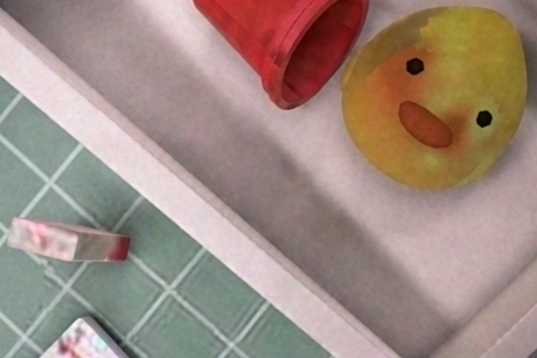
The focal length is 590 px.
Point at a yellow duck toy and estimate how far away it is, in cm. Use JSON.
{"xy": [465, 79], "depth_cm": 10.3}
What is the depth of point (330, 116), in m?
0.140
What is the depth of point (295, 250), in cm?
14.0
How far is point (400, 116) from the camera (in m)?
0.106
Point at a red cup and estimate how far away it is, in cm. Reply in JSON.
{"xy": [301, 35], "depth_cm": 11.3}
